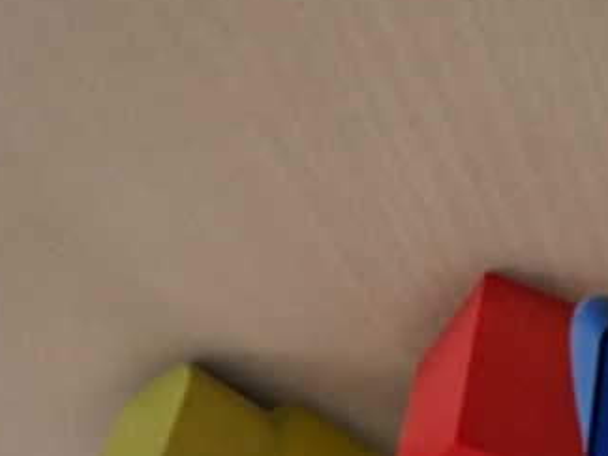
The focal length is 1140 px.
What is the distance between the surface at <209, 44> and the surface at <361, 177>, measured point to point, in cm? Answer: 2.9 cm.
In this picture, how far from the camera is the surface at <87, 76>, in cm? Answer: 16.1 cm.
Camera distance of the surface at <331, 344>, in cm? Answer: 19.6 cm.
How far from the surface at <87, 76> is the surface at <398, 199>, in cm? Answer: 4.7 cm.
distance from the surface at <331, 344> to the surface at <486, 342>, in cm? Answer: 4.0 cm.
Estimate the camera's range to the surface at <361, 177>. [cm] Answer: 16.3 cm.
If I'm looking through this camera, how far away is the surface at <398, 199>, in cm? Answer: 16.4 cm.
